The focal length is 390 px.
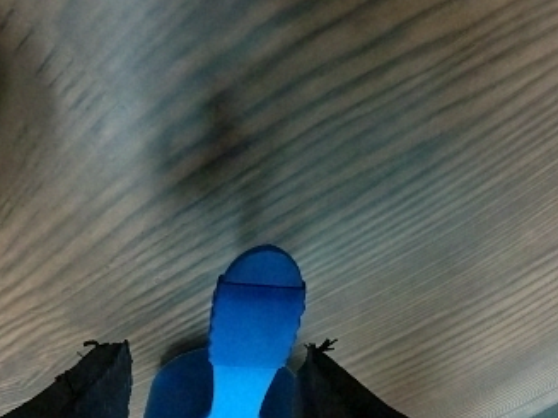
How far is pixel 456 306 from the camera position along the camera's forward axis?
180mm

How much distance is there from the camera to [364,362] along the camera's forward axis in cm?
20.3

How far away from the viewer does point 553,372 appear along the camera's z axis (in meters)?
0.249

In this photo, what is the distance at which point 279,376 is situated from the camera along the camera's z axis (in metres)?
0.168

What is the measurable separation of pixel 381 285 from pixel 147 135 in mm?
115

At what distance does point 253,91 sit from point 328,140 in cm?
2.9

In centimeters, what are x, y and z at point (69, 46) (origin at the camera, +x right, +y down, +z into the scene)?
(-6.1, -5.1, 9.8)

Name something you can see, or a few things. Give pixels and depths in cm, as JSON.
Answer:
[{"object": "blue scoop", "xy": [203, 413], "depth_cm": 13.9}]

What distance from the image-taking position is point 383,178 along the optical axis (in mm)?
135

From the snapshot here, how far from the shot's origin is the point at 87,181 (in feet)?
0.411

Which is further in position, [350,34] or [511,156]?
[511,156]

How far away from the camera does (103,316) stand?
167 millimetres

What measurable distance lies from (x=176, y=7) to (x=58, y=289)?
0.132m

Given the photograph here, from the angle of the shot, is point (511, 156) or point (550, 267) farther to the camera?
point (550, 267)

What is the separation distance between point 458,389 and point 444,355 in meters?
0.059

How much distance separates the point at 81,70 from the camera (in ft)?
0.337

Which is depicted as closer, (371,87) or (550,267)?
(371,87)

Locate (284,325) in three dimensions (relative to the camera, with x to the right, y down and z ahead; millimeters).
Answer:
(2, 32, 104)
